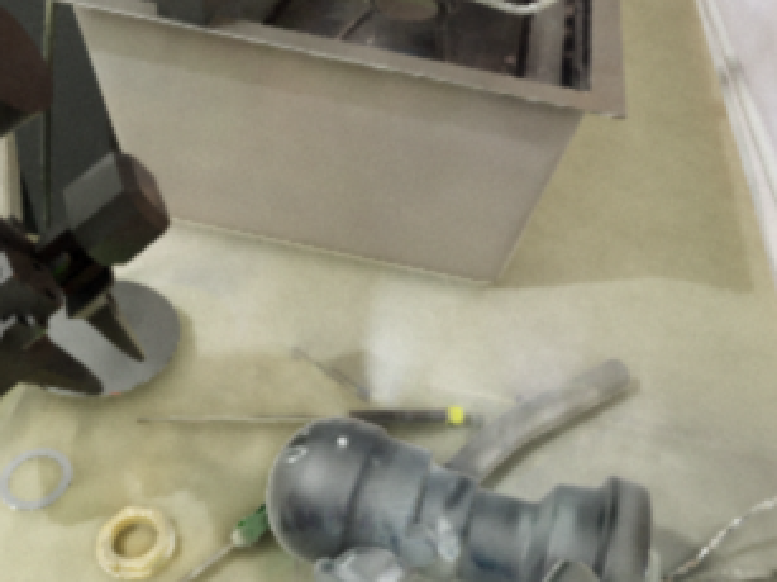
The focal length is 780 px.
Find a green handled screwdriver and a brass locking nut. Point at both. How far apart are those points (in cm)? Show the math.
Green handled screwdriver: at (249, 527), depth: about 48.3 cm
Brass locking nut: at (165, 545), depth: about 47.4 cm
Difference across the image: about 5.0 cm
Depth difference = 48.3 - 47.4 = 0.9 cm
Total distance = sqrt(difference across the image^2 + depth difference^2) = sqrt(5.0^2 + 0.9^2) = 5.1 cm
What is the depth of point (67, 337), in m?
0.570
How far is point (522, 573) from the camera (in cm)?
41.9
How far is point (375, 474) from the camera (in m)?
0.433
